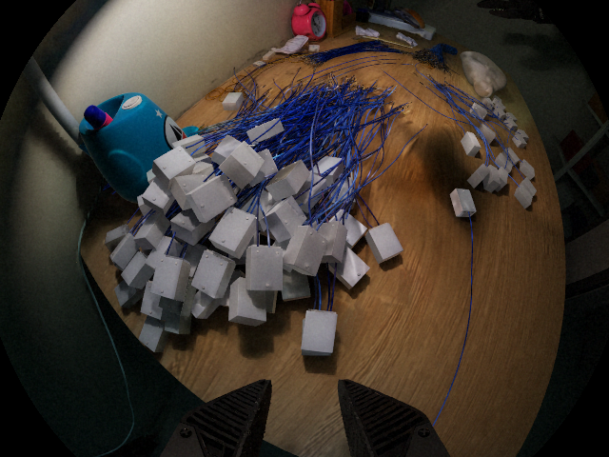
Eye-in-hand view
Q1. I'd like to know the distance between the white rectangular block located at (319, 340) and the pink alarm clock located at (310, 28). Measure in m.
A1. 0.609

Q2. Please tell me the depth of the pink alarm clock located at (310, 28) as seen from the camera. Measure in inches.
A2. 15.0

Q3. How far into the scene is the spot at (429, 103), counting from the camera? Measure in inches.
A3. 13.1

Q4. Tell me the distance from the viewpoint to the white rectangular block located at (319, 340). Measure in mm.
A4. 156

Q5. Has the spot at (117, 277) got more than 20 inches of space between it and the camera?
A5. No

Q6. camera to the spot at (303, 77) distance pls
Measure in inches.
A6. 13.9

